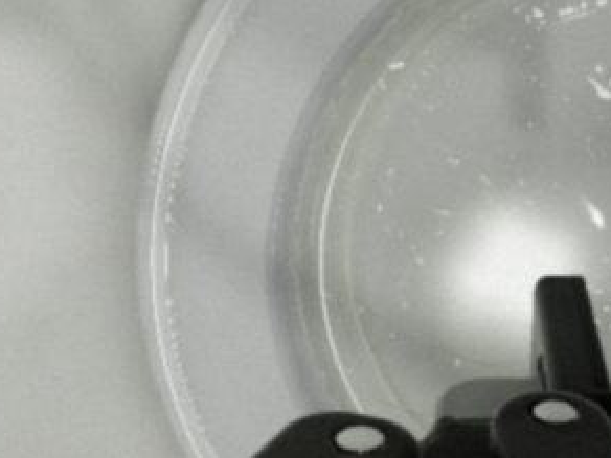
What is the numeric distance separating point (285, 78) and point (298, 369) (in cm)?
5.6

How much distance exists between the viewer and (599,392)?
0.423ft

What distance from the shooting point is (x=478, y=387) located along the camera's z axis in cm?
13.6

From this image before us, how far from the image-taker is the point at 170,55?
22.1 cm

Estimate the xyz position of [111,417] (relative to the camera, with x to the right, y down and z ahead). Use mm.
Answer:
(-37, 37, 249)

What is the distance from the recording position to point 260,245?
0.222 m

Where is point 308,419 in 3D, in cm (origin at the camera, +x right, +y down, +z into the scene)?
(0.0, 1.8, 12.1)

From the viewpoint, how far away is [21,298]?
0.242 metres

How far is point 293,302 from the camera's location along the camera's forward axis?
0.229m

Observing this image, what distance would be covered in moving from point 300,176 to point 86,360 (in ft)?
0.194

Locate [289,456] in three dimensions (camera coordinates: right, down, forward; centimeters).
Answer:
(-0.1, 2.1, 11.4)

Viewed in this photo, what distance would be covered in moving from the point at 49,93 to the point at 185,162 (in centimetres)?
3.1

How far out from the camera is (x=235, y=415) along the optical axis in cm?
23.2

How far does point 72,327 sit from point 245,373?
1.45 inches

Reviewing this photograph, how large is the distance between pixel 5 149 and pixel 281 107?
0.054 meters

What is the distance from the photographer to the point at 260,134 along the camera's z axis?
0.702ft

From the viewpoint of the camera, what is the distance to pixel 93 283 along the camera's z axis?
239mm
